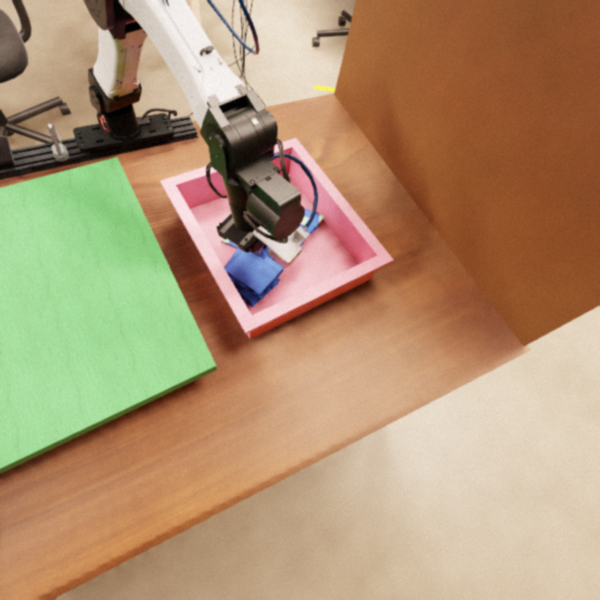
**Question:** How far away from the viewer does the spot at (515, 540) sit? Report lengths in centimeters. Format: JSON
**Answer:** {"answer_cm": 122.4}

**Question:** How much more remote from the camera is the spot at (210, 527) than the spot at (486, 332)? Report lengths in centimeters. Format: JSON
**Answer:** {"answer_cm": 42.5}

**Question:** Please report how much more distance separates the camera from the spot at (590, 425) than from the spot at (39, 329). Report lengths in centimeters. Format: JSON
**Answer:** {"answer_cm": 88.6}

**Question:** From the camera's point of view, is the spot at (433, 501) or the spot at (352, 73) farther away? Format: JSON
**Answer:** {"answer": "spot at (433, 501)"}

